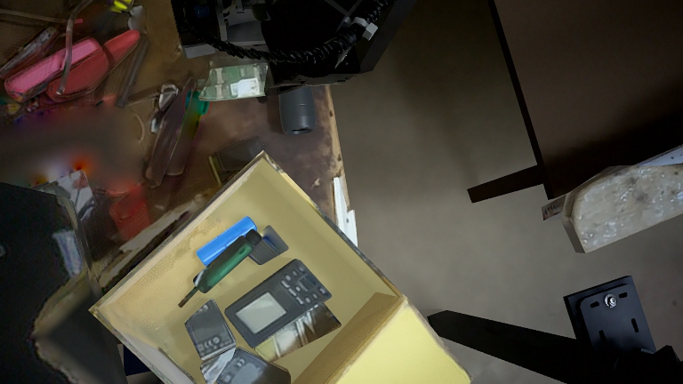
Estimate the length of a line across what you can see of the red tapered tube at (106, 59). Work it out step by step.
True span ≈ 11.1 cm
Opposite edges: (53, 100), (140, 35)
Span in the image = √((140 - 53)² + (100 - 35)²) = 109 px
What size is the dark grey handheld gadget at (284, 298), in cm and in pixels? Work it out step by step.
True span ≈ 9.3 cm
Opposite edges: (238, 331), (315, 277)
Span in the image = √((315 - 238)² + (331 - 277)²) = 94 px
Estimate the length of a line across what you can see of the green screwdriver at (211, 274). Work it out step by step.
True span ≈ 11.2 cm
Opposite edges: (177, 305), (258, 232)
Span in the image = √((258 - 177)² + (305 - 232)²) = 109 px
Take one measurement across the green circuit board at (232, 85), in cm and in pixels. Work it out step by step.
True span ≈ 3.5 cm
Opposite edges: (231, 66), (234, 98)
Span in the image = √((234 - 231)² + (98 - 66)²) = 32 px
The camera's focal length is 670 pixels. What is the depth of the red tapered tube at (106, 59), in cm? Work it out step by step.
Depth = focal length · true span / span in the image = 670 · 11.1 / 109 = 68.2 cm
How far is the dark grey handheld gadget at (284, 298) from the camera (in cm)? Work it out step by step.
Depth = focal length · true span / span in the image = 670 · 9.3 / 94 = 66.3 cm
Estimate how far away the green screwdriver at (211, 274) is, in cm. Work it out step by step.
Depth = focal length · true span / span in the image = 670 · 11.2 / 109 = 68.8 cm
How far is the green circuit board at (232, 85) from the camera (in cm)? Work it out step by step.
Depth = focal length · true span / span in the image = 670 · 3.5 / 32 = 73.3 cm
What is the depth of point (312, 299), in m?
0.67
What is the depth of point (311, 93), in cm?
70.5
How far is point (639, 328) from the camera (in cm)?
73.0
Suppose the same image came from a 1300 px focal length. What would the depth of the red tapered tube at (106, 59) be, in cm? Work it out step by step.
Depth = focal length · true span / span in the image = 1300 · 11.1 / 109 = 132.4 cm
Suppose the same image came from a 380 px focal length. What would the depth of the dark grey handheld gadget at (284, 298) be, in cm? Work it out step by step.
Depth = focal length · true span / span in the image = 380 · 9.3 / 94 = 37.6 cm
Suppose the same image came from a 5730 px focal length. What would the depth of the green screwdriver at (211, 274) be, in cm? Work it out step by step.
Depth = focal length · true span / span in the image = 5730 · 11.2 / 109 = 588.8 cm
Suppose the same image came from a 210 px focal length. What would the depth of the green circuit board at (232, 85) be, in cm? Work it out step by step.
Depth = focal length · true span / span in the image = 210 · 3.5 / 32 = 23.0 cm
